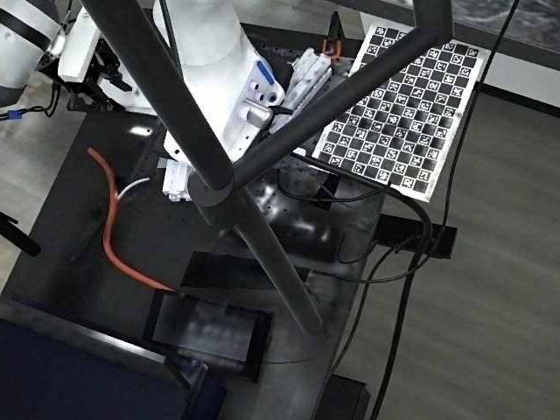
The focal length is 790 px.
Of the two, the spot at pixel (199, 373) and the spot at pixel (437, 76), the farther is the spot at pixel (437, 76).
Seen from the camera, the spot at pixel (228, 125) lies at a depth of 1195 mm.
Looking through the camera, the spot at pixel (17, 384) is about 1095 mm away.
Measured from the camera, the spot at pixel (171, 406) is 1019 mm away.
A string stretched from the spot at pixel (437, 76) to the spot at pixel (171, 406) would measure 675 mm.
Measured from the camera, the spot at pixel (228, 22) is 1109 mm away.
